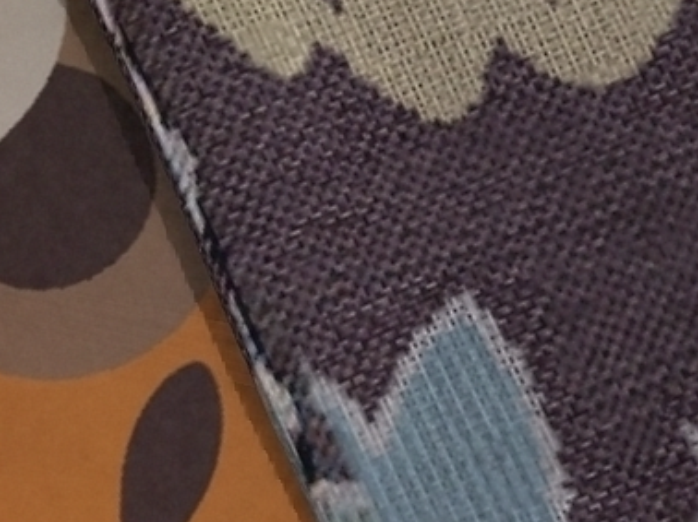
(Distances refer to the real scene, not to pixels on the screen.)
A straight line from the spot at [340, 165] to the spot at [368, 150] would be 8 mm long.
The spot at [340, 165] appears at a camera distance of 208 mm.
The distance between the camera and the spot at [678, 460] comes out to 216 mm.
